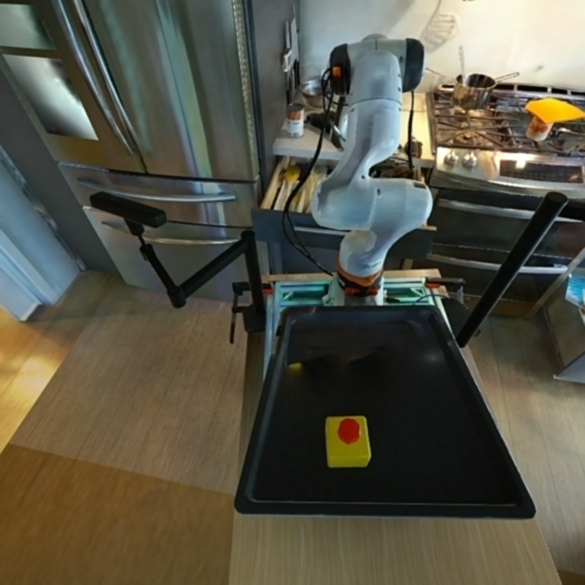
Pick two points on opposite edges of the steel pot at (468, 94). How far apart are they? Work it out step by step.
True size ≈ 14.8 cm
Edges: (485, 74), (485, 106)
Apparent size = 106 - 74 = 32 px
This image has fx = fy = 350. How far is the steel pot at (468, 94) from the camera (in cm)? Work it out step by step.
Distance = focal length * true size / apparent size = 350 * 14.8 / 32 = 161.9 cm
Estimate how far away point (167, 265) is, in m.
1.898
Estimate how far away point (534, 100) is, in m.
1.636
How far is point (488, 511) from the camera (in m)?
0.536
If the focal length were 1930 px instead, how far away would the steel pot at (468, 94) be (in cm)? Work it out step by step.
Distance = focal length * true size / apparent size = 1930 * 14.8 / 32 = 892.6 cm
